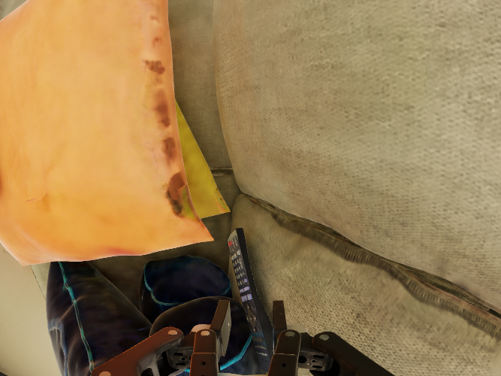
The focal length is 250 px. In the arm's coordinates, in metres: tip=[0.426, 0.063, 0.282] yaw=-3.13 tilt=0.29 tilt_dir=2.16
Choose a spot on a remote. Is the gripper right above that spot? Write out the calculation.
Remote: at (250, 300)
Spot straight below the gripper: (232, 192)
Offset right in the image ≈ 0.009 m
Offset up in the image ≈ -0.076 m
Image right, in the arm's axes = (cos(yaw), sin(yaw)) = (cos(-3.13), sin(-3.13)) = (-1.000, -0.012)
Image up, in the arm's axes = (-sin(yaw), cos(yaw)) = (0.012, -1.000)
Move = offset right × image right + offset up × image up = 0.009 × (-1.000, -0.012) + (-0.076) × (0.012, -1.000) = (-0.010, 0.076) m
Target = tip + move = (0.426, 0.063) + (-0.010, 0.076) = (0.416, 0.139) m
Distance to move = √((-0.010)² + 0.076²) = 0.077 m
Lined up (within 0.02 m)? 0.077 ≥ 0.02, so no
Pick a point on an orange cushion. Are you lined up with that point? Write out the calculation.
Orange cushion: at (114, 88)
Spot straight below the gripper: (232, 192)
Offset right in the image ≈ -0.105 m
Offset up in the image ≈ 0.164 m
Image right, in the arm's axes = (cos(yaw), sin(yaw)) = (cos(-3.13), sin(-3.13)) = (-1.000, -0.012)
Image up, in the arm's axes = (-sin(yaw), cos(yaw)) = (0.012, -1.000)
Move = offset right × image right + offset up × image up = -0.105 × (-1.000, -0.012) + 0.164 × (0.012, -1.000) = (0.107, -0.163) m
Target = tip + move = (0.426, 0.063) + (0.107, -0.163) = (0.533, -0.100) m
Distance to move = √(0.107² + (-0.163)²) = 0.195 m
Lined up (within 0.02 m)? 0.195 ≥ 0.02, so no
